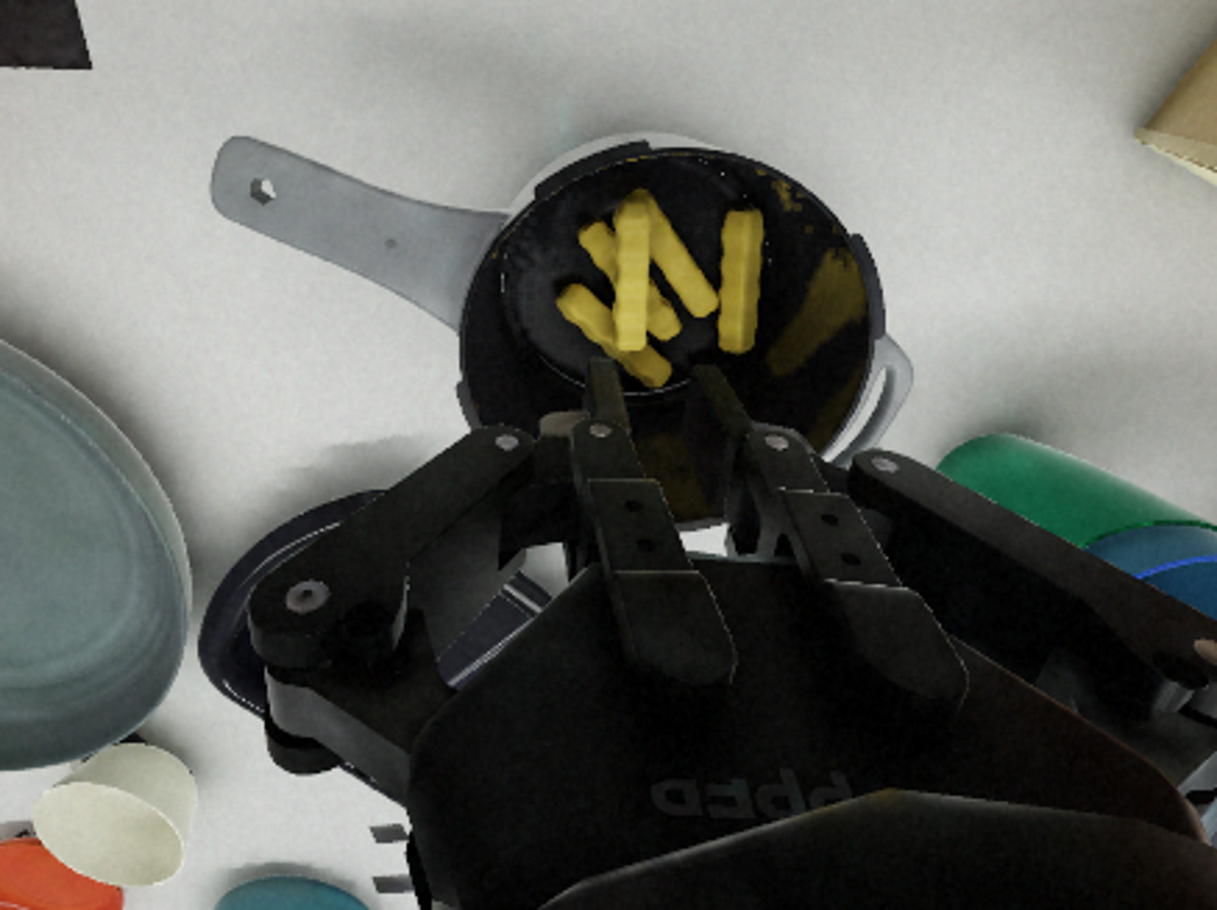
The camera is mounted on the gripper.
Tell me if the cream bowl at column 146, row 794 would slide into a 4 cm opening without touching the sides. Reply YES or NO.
NO
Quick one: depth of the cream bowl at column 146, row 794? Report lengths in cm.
roughly 33.2 cm
